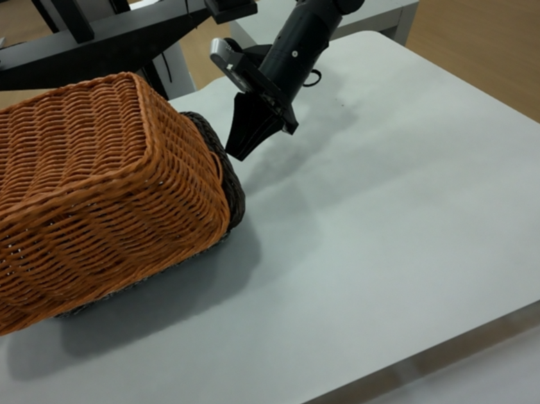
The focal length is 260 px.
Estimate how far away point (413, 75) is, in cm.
49.2
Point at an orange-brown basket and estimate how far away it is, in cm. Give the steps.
Position in the image: (88, 129)
Endpoints: (8, 106), (87, 302)
Span in pixels = sqrt((87 - 8)**2 + (302 - 106)**2) = 211 px
True span ~ 18.4 cm
Depth = focal length * true span / span in pixels = 260 * 18.4 / 211 = 22.7 cm
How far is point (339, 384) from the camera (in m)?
0.243
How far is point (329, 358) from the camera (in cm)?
25.6
